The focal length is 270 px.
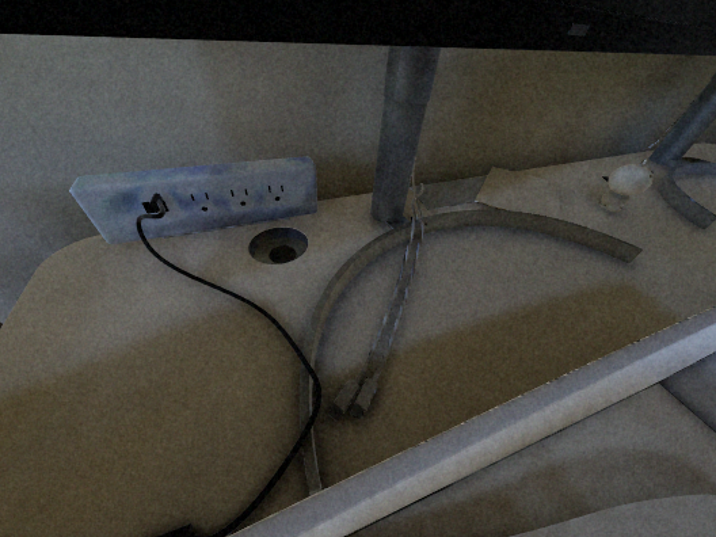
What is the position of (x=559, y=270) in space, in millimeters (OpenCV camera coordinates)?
(225, 0, 305)

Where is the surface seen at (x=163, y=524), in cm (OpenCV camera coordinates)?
(-10.1, 13.1, 14.8)

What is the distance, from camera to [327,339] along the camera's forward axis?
227mm

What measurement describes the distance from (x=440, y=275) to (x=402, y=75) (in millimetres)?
192

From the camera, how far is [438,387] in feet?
0.676

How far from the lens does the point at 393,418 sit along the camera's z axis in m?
0.190

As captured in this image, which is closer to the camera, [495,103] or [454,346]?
[454,346]

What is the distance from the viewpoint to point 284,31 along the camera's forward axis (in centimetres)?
7.7

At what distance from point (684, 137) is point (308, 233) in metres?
0.741

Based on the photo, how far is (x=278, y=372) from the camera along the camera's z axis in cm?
20.6

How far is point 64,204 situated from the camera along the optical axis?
284 millimetres

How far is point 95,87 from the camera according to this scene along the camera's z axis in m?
0.232

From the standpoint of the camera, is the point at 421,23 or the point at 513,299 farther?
the point at 513,299

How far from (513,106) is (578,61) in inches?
4.56

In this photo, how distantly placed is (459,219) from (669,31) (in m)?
0.210

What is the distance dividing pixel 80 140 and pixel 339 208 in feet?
0.882

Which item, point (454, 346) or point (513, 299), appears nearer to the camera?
point (454, 346)

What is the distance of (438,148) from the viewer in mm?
417

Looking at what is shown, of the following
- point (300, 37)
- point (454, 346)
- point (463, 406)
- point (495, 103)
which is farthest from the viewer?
point (495, 103)

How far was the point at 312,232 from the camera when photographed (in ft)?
1.063

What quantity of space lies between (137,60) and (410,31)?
27.1 centimetres

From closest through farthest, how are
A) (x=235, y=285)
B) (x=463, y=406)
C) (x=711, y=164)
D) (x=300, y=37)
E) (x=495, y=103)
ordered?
(x=300, y=37) < (x=463, y=406) < (x=235, y=285) < (x=495, y=103) < (x=711, y=164)

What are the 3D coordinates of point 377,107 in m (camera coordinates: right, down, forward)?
(0.025, -0.208, 0.338)
